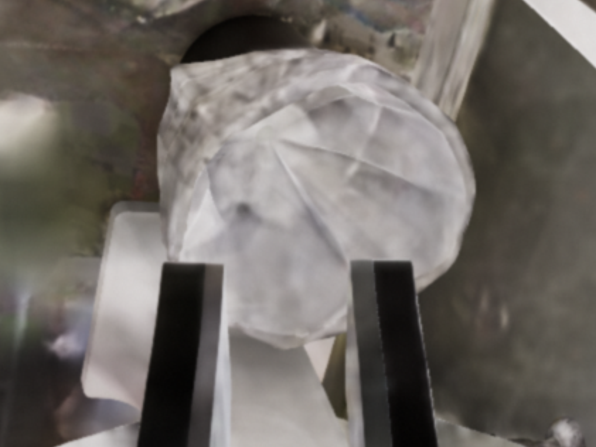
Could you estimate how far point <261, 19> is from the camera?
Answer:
Estimated at 123.9 cm.
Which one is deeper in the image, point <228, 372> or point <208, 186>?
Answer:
It's point <208, 186>.
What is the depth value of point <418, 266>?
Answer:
Estimated at 112.6 cm.
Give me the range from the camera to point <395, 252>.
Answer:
Maybe 114.0 cm.
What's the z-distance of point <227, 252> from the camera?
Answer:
Approximately 114.3 cm.
